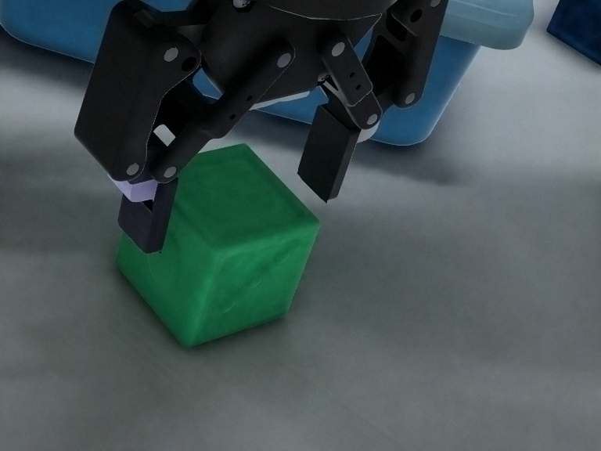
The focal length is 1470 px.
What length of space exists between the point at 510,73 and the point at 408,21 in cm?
28.5

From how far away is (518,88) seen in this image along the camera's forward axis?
32.35 inches

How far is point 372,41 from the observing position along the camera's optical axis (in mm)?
595

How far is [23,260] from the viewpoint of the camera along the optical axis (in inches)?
23.68

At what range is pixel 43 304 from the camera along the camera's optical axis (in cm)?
58.5

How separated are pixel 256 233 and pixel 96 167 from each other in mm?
123

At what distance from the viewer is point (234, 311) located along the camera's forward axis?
0.592m

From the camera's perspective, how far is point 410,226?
2.273ft

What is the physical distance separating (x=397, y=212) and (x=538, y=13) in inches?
10.07

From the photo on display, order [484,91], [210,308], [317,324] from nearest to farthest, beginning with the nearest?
[210,308] < [317,324] < [484,91]

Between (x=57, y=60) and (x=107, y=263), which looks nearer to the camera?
(x=107, y=263)

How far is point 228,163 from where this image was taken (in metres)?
0.601

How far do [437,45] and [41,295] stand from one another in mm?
227

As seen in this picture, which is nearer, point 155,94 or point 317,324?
point 155,94

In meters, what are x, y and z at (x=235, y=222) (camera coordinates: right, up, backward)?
(-0.025, 0.001, -0.572)

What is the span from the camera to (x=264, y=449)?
557 millimetres

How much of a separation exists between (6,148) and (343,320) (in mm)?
169

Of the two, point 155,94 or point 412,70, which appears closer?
point 155,94

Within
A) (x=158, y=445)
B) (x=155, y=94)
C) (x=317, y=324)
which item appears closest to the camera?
(x=155, y=94)

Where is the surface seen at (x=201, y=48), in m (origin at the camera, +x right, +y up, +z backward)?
(-0.034, 0.061, -0.508)

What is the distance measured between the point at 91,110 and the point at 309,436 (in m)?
0.155

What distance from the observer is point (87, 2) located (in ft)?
2.279

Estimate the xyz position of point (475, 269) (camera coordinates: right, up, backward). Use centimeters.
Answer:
(8.1, -2.0, -68.1)
